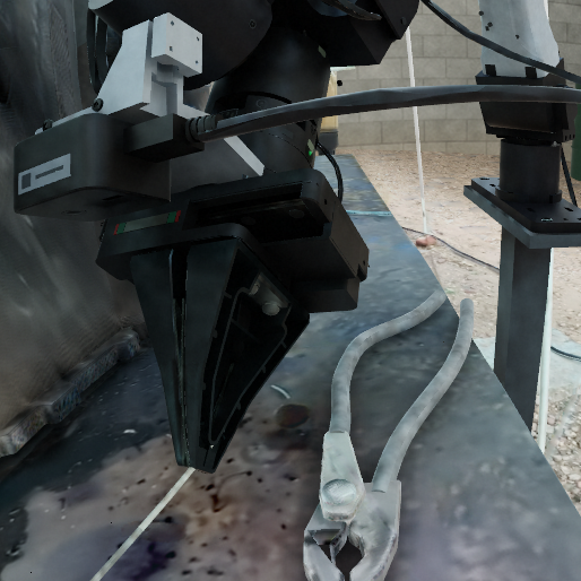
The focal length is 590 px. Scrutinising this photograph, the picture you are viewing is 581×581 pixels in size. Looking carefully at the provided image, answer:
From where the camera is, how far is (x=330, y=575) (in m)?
0.171

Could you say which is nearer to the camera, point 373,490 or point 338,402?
point 373,490

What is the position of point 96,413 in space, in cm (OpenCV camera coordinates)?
(-10.5, 6.2, 30.0)

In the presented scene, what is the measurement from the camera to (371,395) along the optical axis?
28.5cm

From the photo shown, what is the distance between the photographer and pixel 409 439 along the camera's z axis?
0.237 meters

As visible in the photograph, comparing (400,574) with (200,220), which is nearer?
(400,574)

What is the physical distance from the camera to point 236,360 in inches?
9.83

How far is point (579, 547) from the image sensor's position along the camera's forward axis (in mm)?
174

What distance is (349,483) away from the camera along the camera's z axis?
20.4cm

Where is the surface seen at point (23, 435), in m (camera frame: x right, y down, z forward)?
(-0.137, 0.067, 0.270)

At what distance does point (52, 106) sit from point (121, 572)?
0.834 ft

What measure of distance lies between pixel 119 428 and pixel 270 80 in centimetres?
18.1

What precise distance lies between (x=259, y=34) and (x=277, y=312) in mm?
120

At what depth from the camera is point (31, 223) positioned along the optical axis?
30.4 cm

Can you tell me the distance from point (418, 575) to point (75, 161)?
17.1cm

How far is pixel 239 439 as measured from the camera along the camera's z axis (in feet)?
0.863

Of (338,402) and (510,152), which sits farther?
(510,152)
